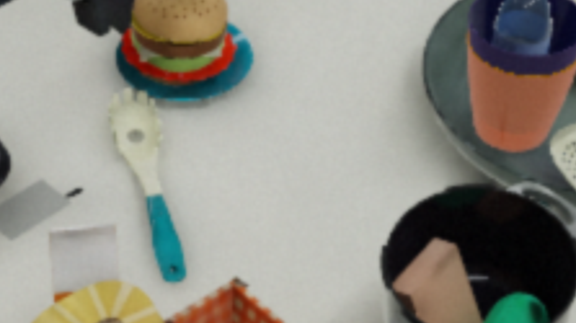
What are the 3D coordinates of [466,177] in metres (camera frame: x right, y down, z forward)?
(0.122, 0.011, 1.153)

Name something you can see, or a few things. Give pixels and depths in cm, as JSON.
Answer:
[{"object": "toy burger", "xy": [174, 9], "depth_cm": 117.4}]

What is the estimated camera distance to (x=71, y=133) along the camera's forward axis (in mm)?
1177

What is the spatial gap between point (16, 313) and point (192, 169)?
0.557 ft

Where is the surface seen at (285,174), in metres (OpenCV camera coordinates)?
(-0.002, 0.009, 1.151)

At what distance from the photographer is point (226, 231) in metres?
1.110

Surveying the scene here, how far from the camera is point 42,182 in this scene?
113.9cm

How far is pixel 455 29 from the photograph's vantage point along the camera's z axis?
48.70 inches

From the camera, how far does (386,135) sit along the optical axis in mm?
1182

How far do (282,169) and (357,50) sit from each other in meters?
0.141

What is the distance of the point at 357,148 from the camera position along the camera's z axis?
1.172 meters

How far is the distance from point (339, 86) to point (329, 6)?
0.094 m

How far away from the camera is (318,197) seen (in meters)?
1.135

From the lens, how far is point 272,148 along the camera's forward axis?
1.170 metres
